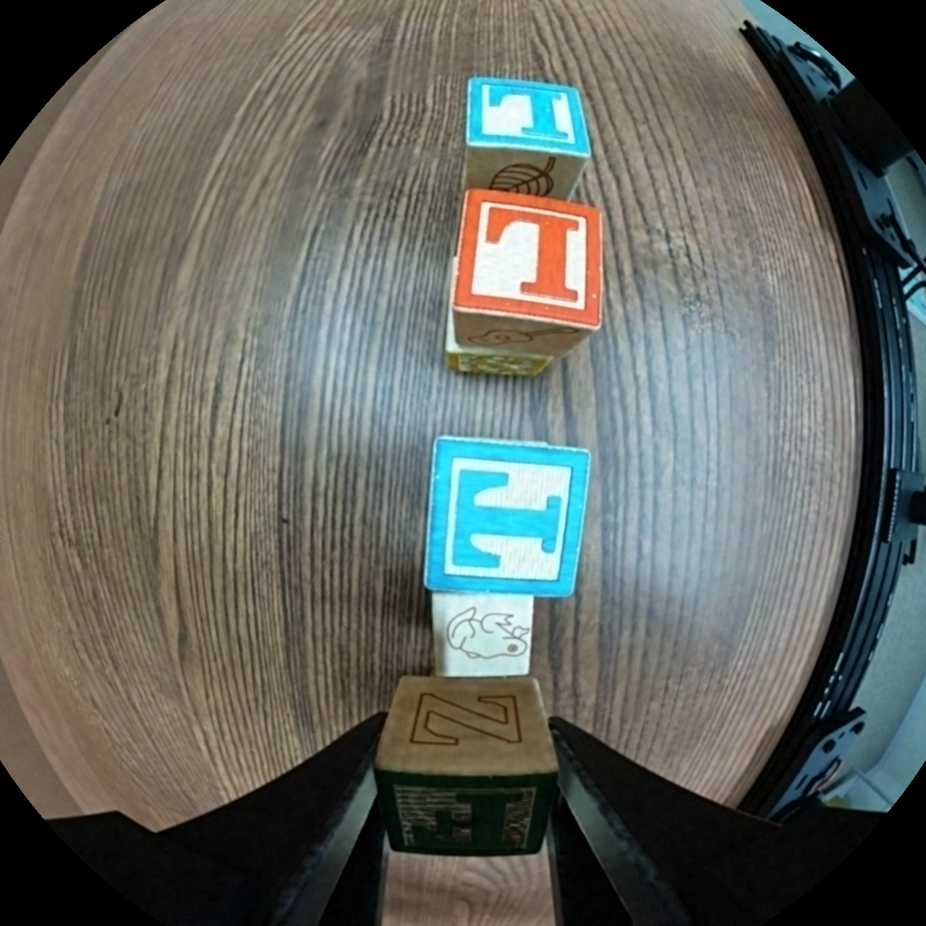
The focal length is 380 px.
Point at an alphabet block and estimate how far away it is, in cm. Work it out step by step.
Pixel: (495, 532)
Endpoints: (429, 511), (582, 524)
Size in the image = √((582 − 429)² + (524 − 511)²) = 154 px
Actual size ≈ 2.9 cm
Depth = focal length × actual size ÷ size in the image = 380 × 2.9 ÷ 154 = 7.2 cm
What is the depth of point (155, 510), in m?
0.134
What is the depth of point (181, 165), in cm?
12.3
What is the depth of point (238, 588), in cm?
13.6
